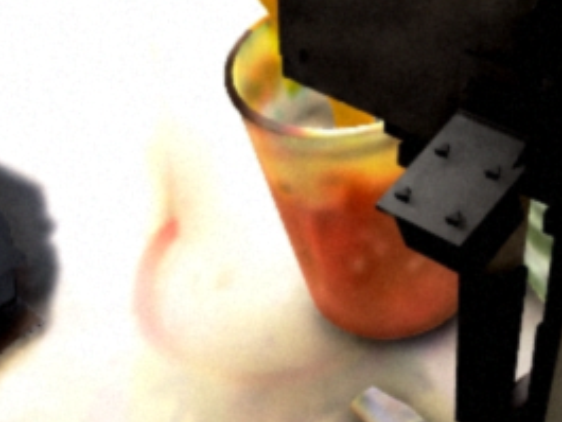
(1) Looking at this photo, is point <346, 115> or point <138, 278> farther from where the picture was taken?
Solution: point <138, 278>
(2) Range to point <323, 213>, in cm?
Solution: about 55.9 cm
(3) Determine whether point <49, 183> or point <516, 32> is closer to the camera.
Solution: point <516, 32>
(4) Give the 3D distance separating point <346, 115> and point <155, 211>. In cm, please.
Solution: about 17.2 cm
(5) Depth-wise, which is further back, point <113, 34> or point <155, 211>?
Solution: point <113, 34>
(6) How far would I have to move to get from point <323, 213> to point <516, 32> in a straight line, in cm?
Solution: about 26.3 cm
